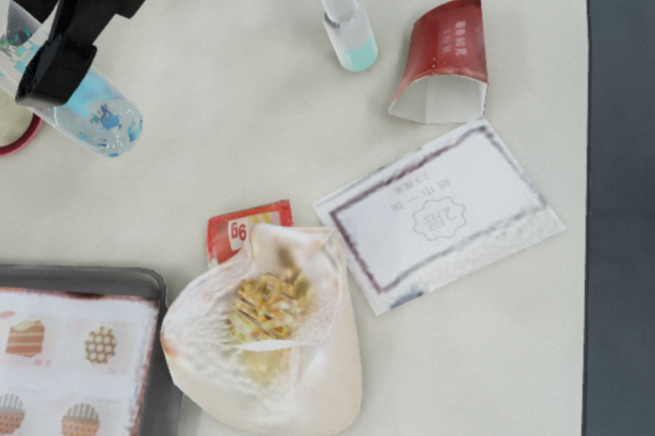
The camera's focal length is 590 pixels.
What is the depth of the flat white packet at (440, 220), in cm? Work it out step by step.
True size ≈ 12.6 cm
Endpoints: (406, 153), (468, 273)
Apparent size = √((468 - 406)² + (273 - 153)²) = 135 px
Depth = focal length · true size / apparent size = 590 · 12.6 / 135 = 55.1 cm
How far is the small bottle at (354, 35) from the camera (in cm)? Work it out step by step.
True size ≈ 3.8 cm
Endpoints: (333, 45), (371, 28)
Apparent size = √((371 - 333)² + (45 - 28)²) = 42 px
Depth = focal length · true size / apparent size = 590 · 3.8 / 42 = 53.4 cm
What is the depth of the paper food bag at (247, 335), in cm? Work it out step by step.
True size ≈ 15.7 cm
Endpoints: (162, 347), (355, 322)
Apparent size = √((355 - 162)² + (347 - 322)²) = 195 px
Depth = focal length · true size / apparent size = 590 · 15.7 / 195 = 47.5 cm
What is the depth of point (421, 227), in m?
0.516
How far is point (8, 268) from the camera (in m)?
0.593
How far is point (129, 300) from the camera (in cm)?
56.6
